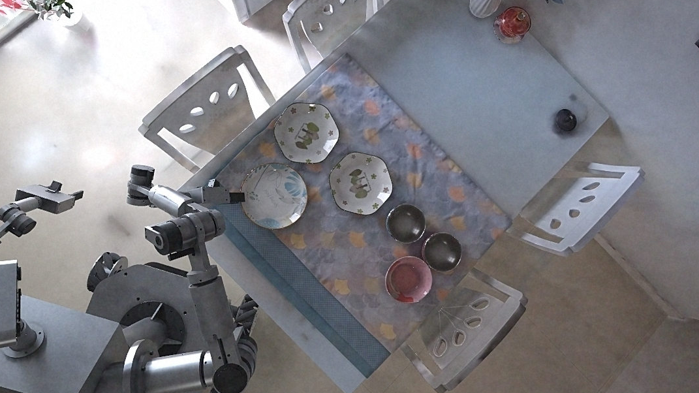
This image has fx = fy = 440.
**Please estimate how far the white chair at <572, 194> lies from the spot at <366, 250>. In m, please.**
0.75m.

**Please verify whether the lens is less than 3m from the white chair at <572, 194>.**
Yes.

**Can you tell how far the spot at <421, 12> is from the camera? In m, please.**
1.51m.

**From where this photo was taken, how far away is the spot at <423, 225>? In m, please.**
1.39m.

